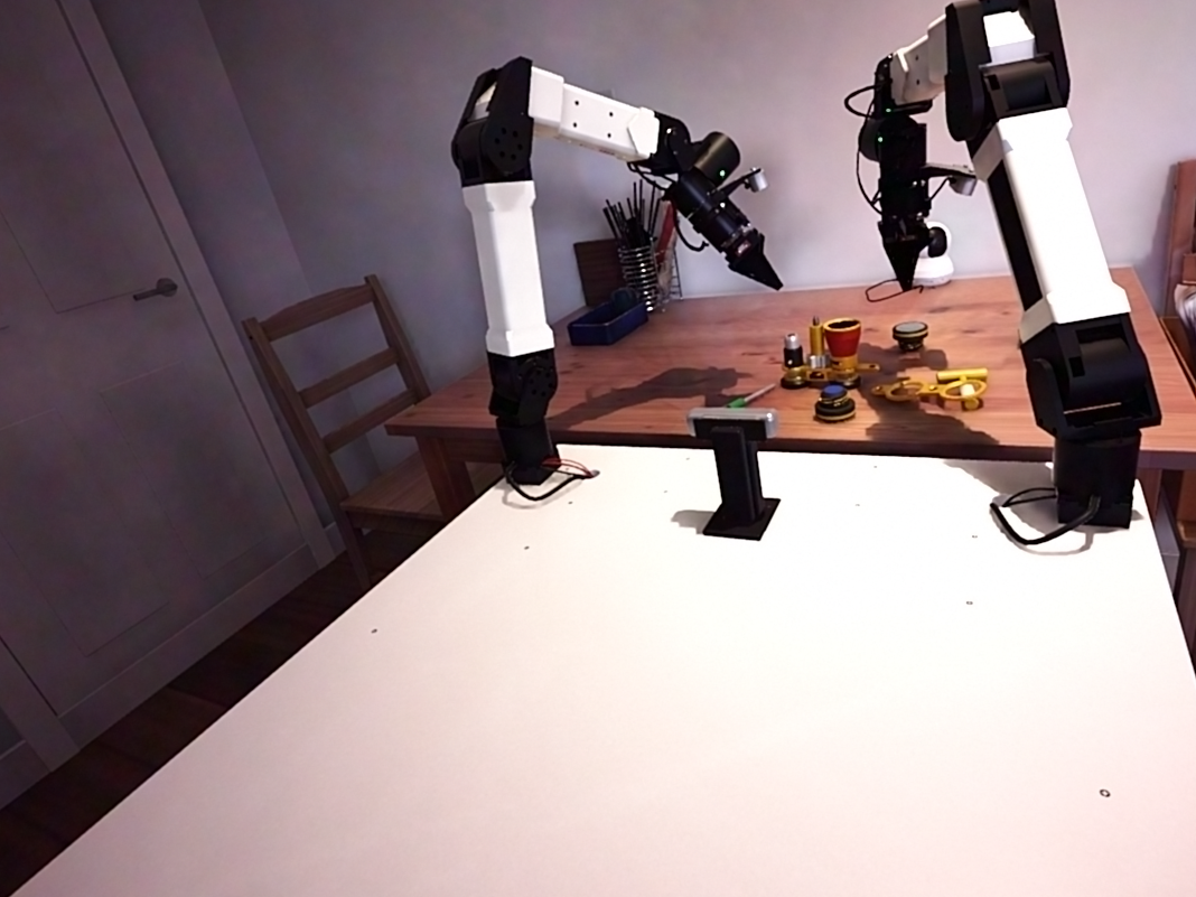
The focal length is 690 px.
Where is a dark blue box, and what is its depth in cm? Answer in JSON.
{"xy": [589, 326], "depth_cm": 142.1}
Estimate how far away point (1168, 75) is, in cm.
114.4
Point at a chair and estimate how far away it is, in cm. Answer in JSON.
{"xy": [411, 485], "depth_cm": 172.0}
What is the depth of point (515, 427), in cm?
83.2
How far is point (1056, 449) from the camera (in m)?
0.59
